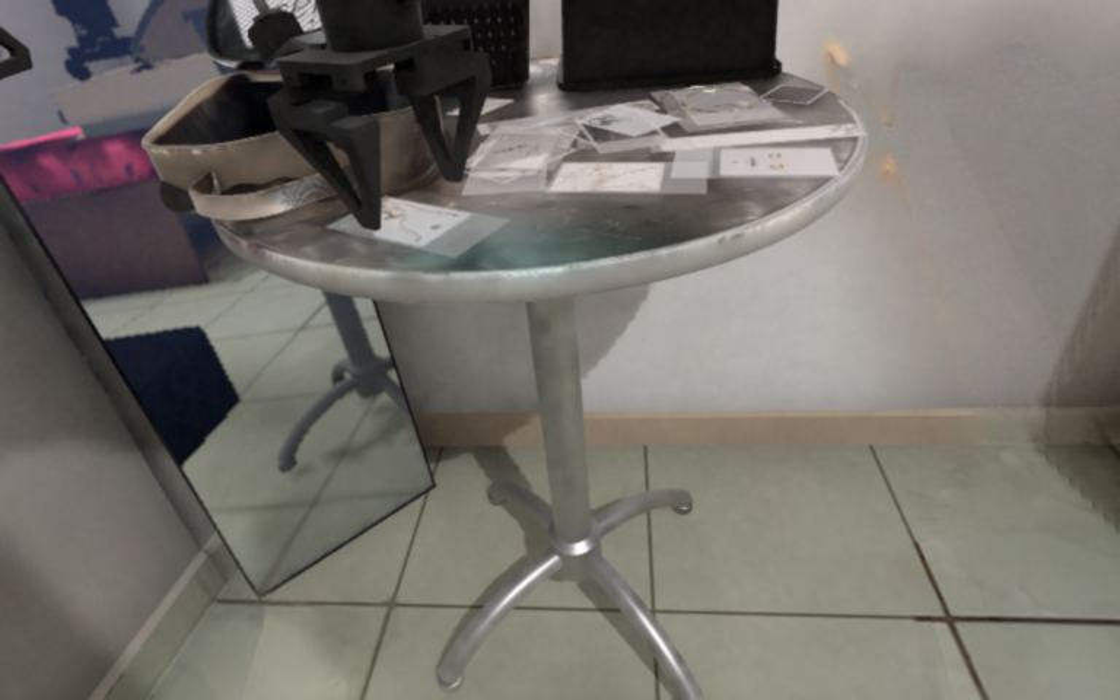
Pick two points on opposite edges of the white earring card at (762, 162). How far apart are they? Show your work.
Real span ≈ 12.0 cm
Edges: (673, 162), (836, 162)
Span in the image = 836 - 673 = 163 px
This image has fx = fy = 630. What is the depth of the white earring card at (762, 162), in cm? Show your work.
Distance from the camera = focal length × real span / span in the image = 630 × 12.0 / 163 = 46.4 cm
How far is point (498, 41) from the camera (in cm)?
70.3
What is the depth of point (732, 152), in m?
0.501
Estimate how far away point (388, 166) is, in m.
0.479
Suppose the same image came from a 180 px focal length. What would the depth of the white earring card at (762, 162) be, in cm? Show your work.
Distance from the camera = focal length × real span / span in the image = 180 × 12.0 / 163 = 13.3 cm
